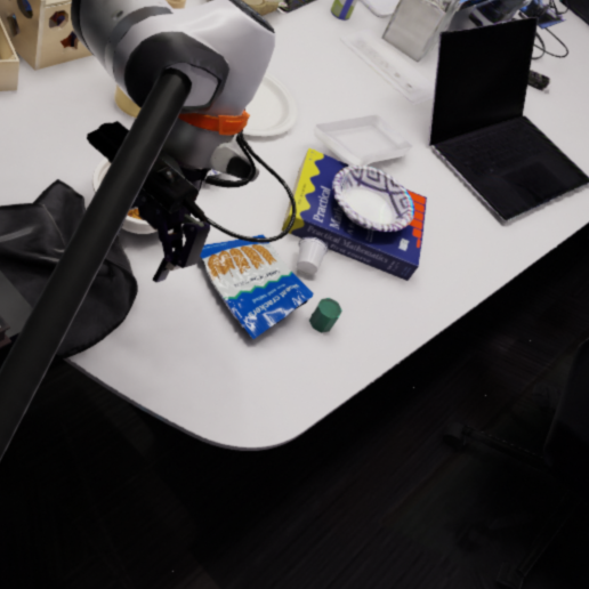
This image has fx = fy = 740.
Prompt: How much distance separates the camera from the chair at (585, 426)? Use m. Reply in plain English.
Response: Roughly 1.65 m from the viewpoint.

Prompt: How much distance separates the camera from the white tray at (347, 143)? Use m. Reply in plain English.
Response: Roughly 1.41 m from the viewpoint.

Prompt: How much distance separates the camera from the tissue box at (422, 18)? Use m. Reply in plain English.
Response: Roughly 1.69 m from the viewpoint.

